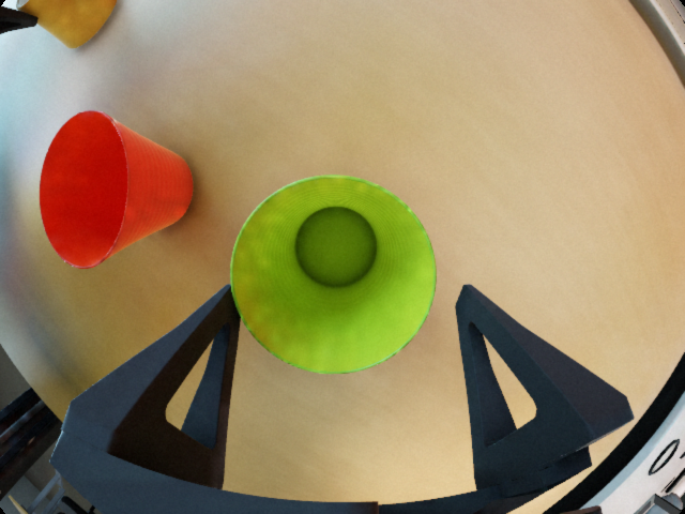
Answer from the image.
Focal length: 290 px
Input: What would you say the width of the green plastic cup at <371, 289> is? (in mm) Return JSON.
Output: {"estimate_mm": 78}
